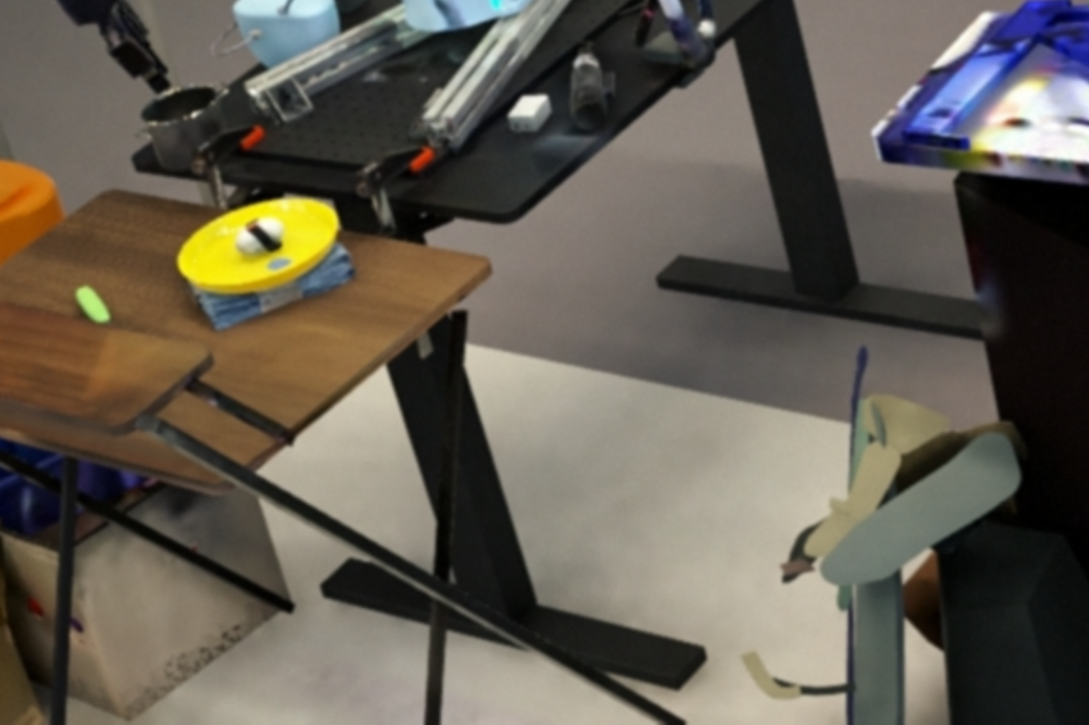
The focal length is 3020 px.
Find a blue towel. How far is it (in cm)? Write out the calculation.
Position in the image: (336, 260)
Endpoints: (196, 304), (353, 268)
Span in pixels = √((353 - 196)² + (304 - 268)²) = 161 px
Real span ≈ 17.9 cm
Depth = focal length × real span / span in pixels = 3020 × 17.9 / 161 = 335.8 cm
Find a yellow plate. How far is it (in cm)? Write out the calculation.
Position in the image: (208, 257)
Endpoints: (182, 272), (337, 221)
Span in pixels = √((337 - 182)² + (272 - 221)²) = 163 px
Real span ≈ 18.1 cm
Depth = focal length × real span / span in pixels = 3020 × 18.1 / 163 = 335.3 cm
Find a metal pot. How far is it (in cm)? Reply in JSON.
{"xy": [178, 123], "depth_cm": 356.5}
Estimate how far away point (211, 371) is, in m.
3.22
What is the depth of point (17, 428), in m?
3.21
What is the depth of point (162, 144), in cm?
358.7
